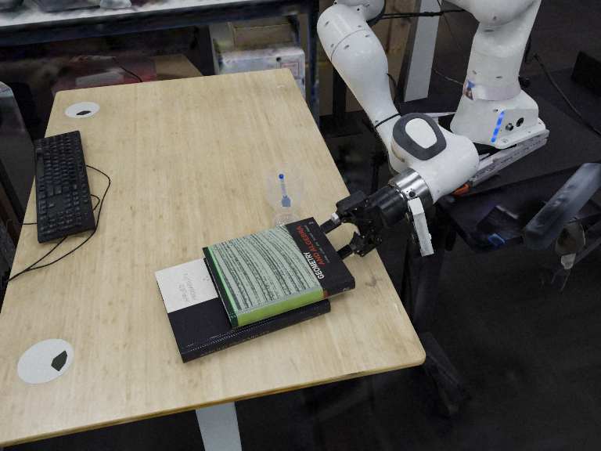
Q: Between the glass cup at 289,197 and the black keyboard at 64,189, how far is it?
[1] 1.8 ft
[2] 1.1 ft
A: [1]
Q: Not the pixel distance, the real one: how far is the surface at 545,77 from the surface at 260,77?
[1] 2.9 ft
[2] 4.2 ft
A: [1]
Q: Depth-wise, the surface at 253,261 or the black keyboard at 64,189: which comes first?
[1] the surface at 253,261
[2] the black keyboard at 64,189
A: [1]
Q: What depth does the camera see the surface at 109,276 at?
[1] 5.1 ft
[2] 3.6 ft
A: [2]
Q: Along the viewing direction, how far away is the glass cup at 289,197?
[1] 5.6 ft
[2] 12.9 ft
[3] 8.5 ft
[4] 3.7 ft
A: [4]
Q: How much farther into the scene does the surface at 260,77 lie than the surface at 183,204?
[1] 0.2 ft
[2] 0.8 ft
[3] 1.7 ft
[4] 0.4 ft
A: [3]
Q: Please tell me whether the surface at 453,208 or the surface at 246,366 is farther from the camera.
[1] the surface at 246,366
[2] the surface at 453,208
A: [2]
